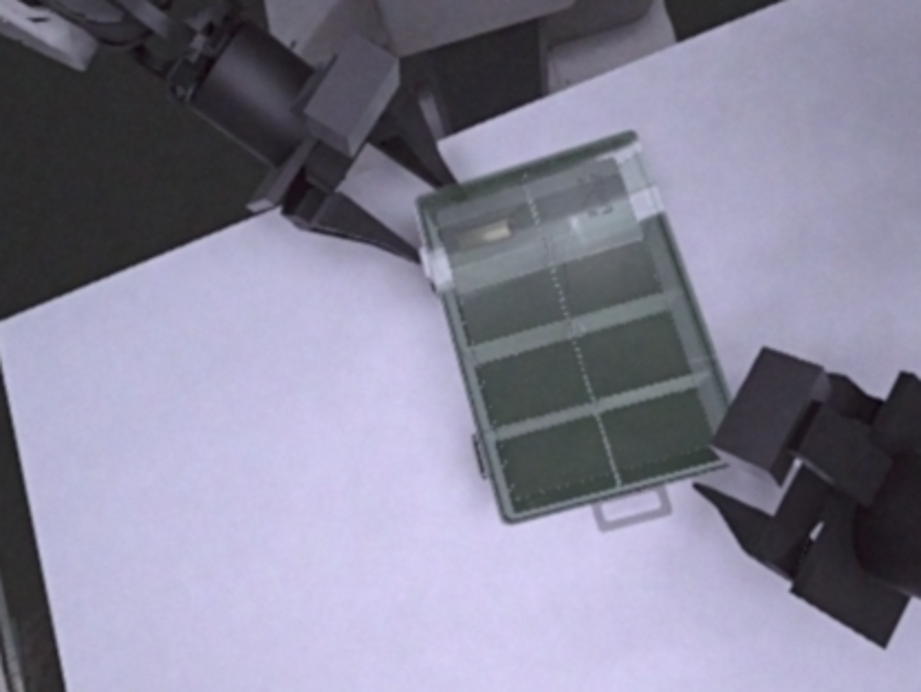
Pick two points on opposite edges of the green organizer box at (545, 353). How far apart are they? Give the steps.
Real size ~ 13.4 cm
Edge pixels: (460, 380), (700, 306)
Apparent size = sqrt((700 - 460)**2 + (380 - 306)**2) = 251 px
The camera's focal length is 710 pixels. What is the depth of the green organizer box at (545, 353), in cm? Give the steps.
Distance from the camera = focal length * real size / apparent size = 710 * 13.4 / 251 = 37.9 cm
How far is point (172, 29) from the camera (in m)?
0.33
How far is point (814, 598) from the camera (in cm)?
28.1
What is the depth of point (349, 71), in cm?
30.5
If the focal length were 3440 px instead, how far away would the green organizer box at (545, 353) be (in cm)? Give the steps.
Distance from the camera = focal length * real size / apparent size = 3440 * 13.4 / 251 = 183.6 cm
